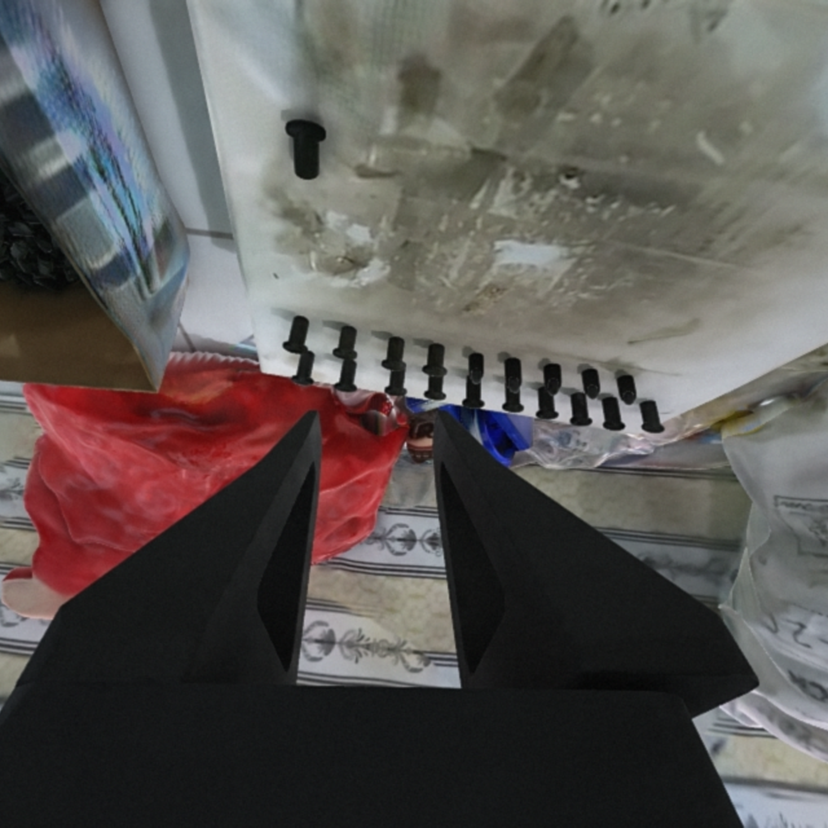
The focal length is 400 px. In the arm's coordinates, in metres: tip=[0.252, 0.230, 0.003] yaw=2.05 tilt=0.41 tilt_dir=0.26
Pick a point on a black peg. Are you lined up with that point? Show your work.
Black peg: pixel (308, 154)
Where the gripper would land: (399, 206)
Error right in the image ≈ -0.033 m
Error up in the image ≈ 0.024 m
Image right, in the arm's axes = (cos(yaw), sin(yaw)) = (cos(2.05), sin(2.05)) = (-0.461, 0.887)
Image up, in the arm's axes = (-sin(yaw), cos(yaw)) = (-0.887, -0.461)
Move = error right * image right + error up * image up = -0.033 * (-0.461, 0.887) + 0.024 * (-0.887, -0.461) = (-0.006, -0.040) m
Goal = tip + move = (0.252, 0.230) + (-0.006, -0.040) = (0.246, 0.190) m
Distance to move = sqrt((-0.006)^2 + (-0.040)^2) = 0.040 m
Lined up (within 0.02 m)? 0.040 >= 0.02, so no
